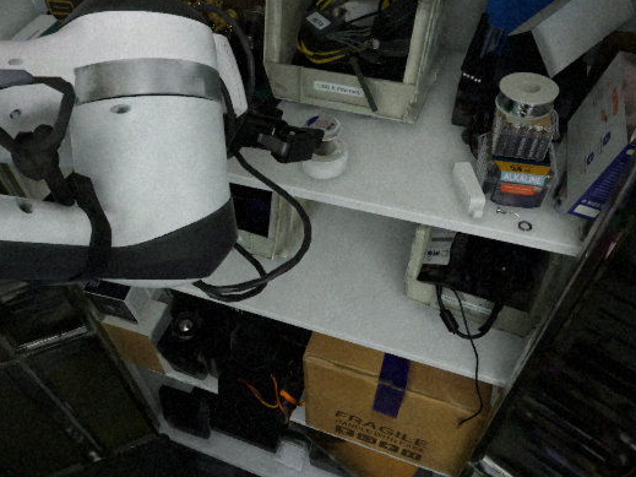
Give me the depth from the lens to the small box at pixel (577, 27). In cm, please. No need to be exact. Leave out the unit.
63

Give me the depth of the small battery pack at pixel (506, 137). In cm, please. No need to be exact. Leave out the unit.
59

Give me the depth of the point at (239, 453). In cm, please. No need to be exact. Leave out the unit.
159

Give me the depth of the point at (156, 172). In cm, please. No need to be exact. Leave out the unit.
28

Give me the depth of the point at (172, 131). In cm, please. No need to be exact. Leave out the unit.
28

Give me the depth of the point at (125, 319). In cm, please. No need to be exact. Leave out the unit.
118

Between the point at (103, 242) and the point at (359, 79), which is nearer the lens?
point at (103, 242)

